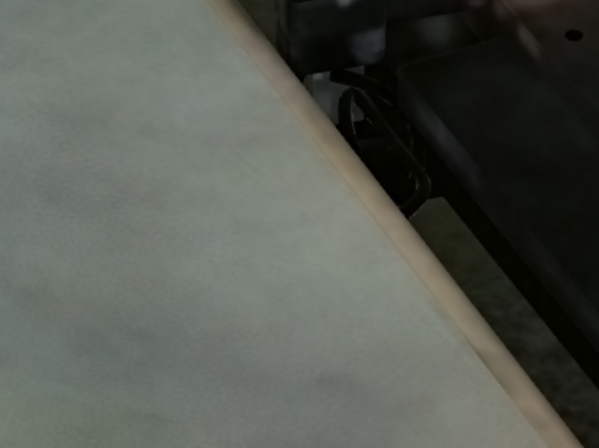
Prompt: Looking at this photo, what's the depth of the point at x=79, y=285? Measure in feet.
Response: around 4.4 feet

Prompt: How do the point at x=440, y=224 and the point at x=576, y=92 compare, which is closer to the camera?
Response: the point at x=576, y=92

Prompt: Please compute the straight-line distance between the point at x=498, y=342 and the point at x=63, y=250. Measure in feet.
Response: around 0.5 feet

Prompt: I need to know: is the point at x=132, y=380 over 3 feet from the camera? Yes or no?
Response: yes

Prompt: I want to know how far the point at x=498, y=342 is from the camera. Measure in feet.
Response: around 4.4 feet

